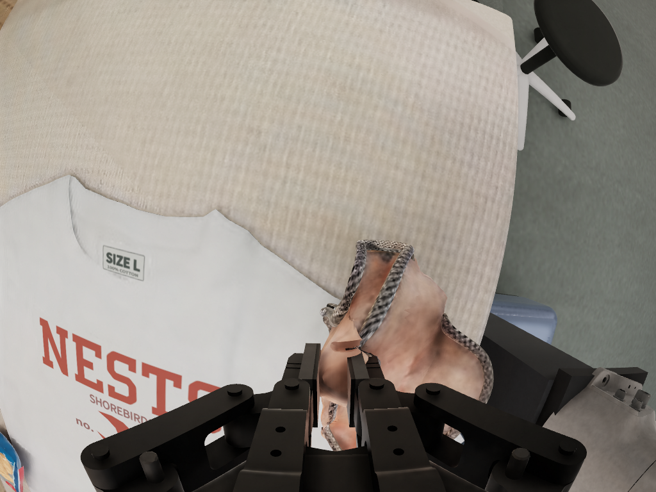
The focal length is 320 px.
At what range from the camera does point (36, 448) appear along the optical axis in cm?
26.3

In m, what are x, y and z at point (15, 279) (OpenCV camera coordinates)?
(-0.360, 0.039, 0.246)

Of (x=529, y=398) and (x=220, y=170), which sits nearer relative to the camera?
(x=220, y=170)

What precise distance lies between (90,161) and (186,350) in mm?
205

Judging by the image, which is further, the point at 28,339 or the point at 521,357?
the point at 521,357

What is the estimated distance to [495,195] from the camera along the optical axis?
0.872ft

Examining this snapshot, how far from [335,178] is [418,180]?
0.070 meters

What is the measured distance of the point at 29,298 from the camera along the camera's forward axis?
9.77 inches

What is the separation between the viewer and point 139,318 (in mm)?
257

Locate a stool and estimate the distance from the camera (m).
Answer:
(599, 47), 0.535 m

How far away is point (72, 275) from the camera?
25.0 cm

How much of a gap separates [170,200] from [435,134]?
237 millimetres

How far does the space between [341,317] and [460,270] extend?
16.0cm

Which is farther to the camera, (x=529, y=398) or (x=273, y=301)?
(x=529, y=398)

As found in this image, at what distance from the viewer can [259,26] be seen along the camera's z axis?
9.58 inches

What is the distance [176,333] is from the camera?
25.9 cm

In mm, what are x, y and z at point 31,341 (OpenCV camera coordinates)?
(-349, 112, 252)

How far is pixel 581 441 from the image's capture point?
8.66 inches
